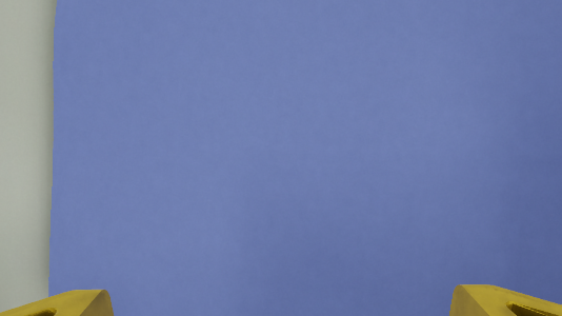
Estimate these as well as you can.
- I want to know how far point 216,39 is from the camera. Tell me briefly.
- Its depth is about 6.4 inches.
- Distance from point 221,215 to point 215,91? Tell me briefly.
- Approximately 1.3 inches.
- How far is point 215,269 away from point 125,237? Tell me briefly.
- Just about 1.0 inches.
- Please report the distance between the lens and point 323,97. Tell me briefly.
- That's 6.4 inches.
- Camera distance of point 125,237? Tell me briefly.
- It's roughly 6.5 inches from the lens.
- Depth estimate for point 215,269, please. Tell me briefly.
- It's about 6.5 inches away.
